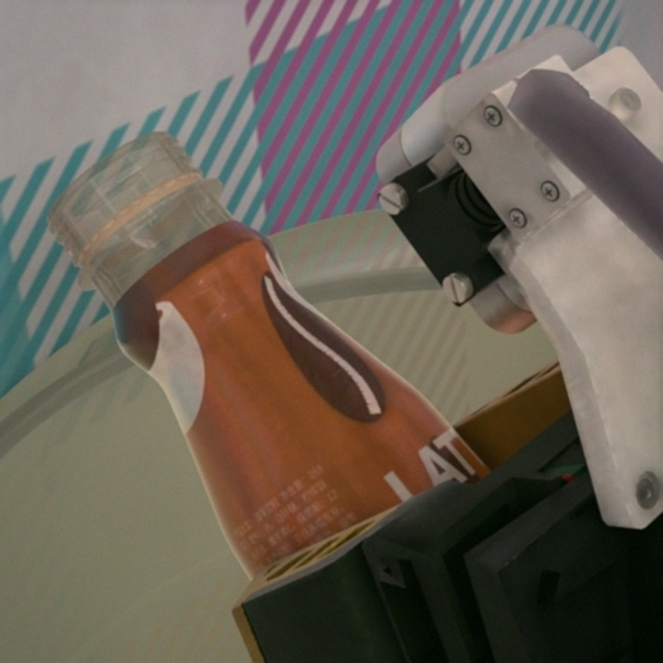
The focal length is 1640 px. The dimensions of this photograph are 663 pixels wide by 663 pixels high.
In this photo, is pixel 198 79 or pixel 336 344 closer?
pixel 336 344

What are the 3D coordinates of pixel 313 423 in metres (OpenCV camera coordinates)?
(-0.004, 0.019, 0.343)

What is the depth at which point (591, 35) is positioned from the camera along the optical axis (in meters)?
0.581

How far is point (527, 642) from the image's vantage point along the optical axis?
0.262 metres

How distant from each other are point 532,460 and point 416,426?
0.222 feet

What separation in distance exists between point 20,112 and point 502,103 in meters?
0.208

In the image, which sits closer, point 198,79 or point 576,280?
point 576,280

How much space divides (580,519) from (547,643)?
0.069ft

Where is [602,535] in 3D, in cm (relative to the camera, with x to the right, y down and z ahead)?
(4.5, 3.4, 27.0)

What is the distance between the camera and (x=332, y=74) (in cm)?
49.4

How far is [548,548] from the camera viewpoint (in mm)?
265

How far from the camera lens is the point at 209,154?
471 mm

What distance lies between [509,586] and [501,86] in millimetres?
78

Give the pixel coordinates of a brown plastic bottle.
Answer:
(222, 363)

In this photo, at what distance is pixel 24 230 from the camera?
0.434 metres

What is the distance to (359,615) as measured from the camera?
0.285 metres

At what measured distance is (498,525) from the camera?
28.1cm

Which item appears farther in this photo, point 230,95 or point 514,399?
point 230,95
